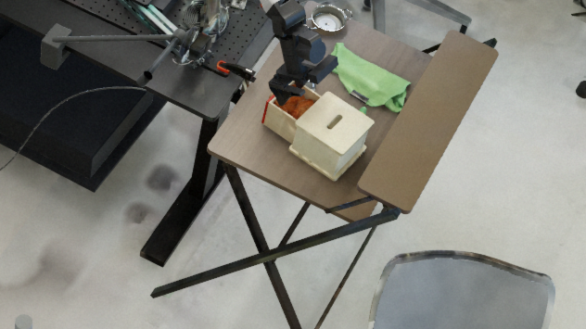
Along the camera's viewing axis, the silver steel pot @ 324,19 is 437 cm out.
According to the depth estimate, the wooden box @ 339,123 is 400 cm from the camera.
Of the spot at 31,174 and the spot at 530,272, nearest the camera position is the spot at 530,272.
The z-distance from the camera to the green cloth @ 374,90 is 421 cm.
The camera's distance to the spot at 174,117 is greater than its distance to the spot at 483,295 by 124 cm.
